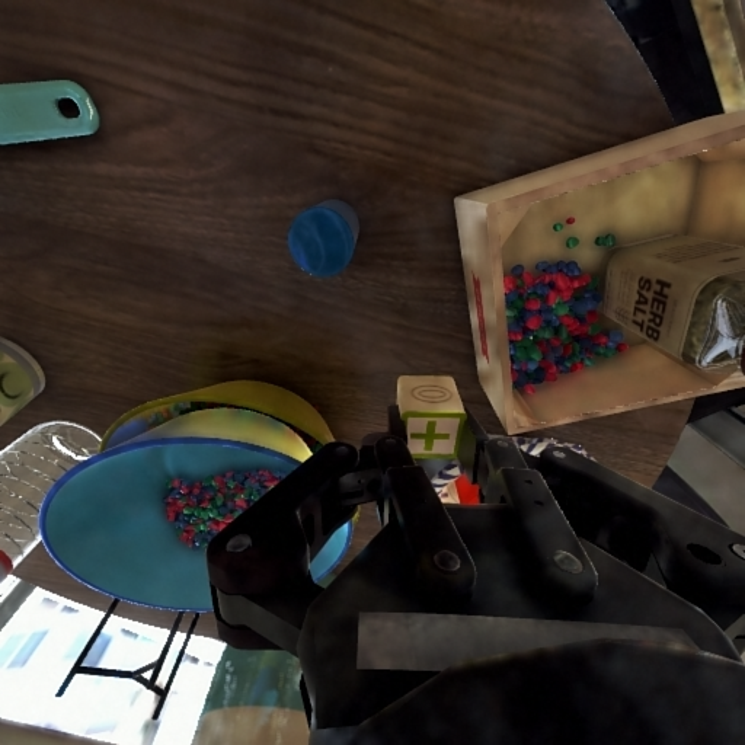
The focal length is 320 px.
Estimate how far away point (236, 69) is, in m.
0.159
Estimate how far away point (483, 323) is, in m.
0.188
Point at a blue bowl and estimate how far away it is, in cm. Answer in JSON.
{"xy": [141, 559], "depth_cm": 23.4}
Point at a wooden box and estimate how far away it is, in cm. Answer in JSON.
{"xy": [690, 198], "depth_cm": 18.1}
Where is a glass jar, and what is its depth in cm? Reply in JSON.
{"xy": [658, 274], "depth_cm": 15.7}
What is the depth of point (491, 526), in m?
0.086
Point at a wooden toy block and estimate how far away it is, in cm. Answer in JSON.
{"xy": [445, 419], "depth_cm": 14.8}
